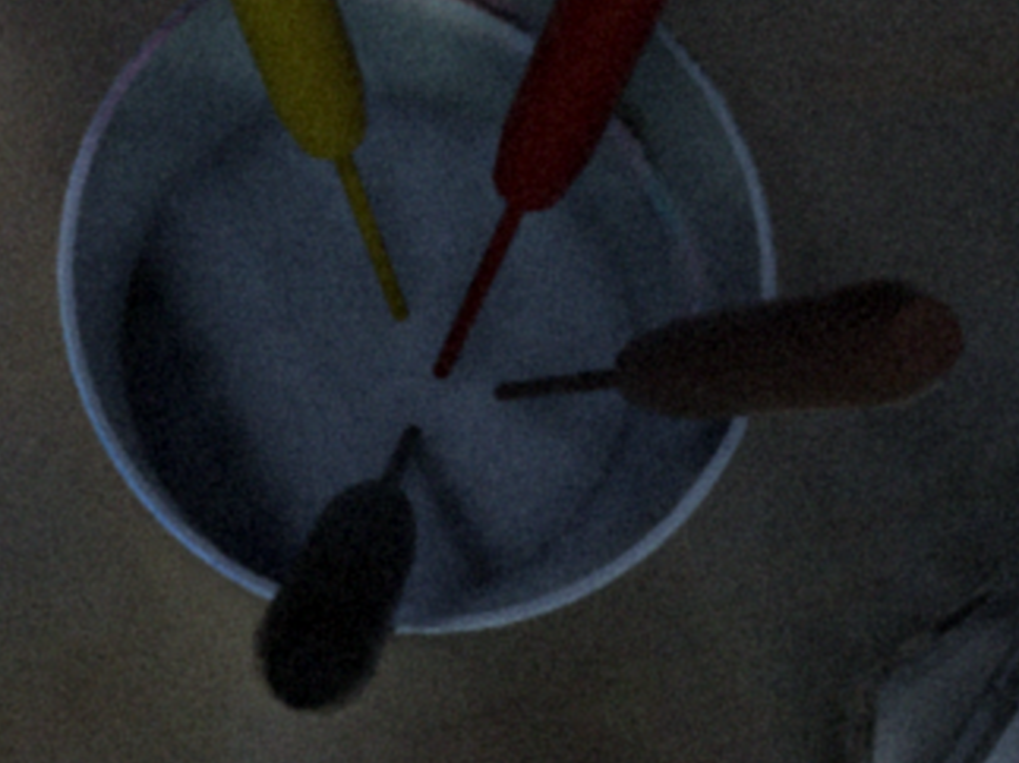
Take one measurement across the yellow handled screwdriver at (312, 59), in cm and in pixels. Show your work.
Physical span ≈ 1.7 cm
Opposite edges: (261, 80), (352, 44)
Apparent span = √((352 − 261)² + (80 − 44)²) = 98 px
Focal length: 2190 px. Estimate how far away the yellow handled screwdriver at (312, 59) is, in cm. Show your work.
Distance = focal length × physical span ÷ apparent span = 2190 × 1.7 ÷ 98 = 38.0 cm
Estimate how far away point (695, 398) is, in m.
0.35
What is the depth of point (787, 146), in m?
0.49
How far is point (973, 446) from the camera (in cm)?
47.5
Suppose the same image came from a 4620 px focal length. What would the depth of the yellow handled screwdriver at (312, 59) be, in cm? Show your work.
Distance = focal length × physical span ÷ apparent span = 4620 × 1.7 ÷ 98 = 80.1 cm
